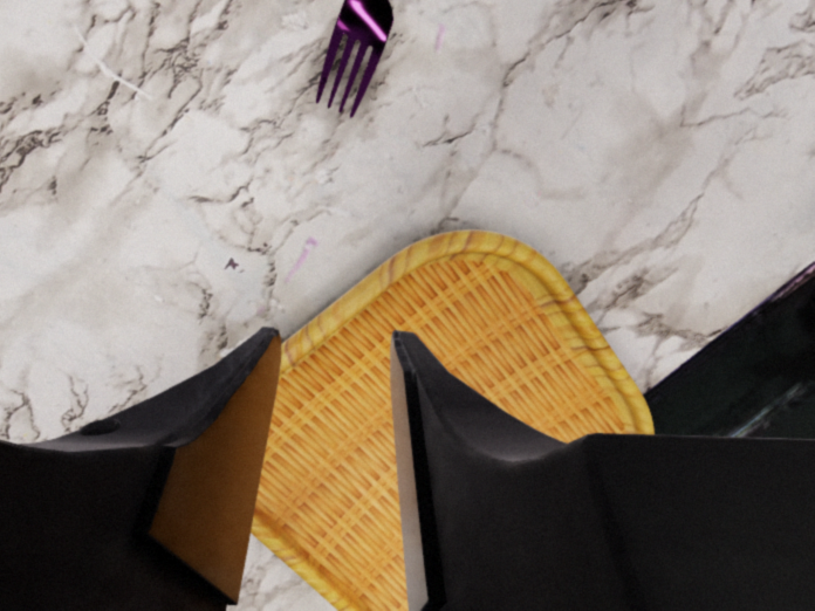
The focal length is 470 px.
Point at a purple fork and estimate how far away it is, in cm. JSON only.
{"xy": [357, 9], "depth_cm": 21.1}
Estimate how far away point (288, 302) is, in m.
0.24
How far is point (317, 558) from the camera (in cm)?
25.1
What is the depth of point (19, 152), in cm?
20.8
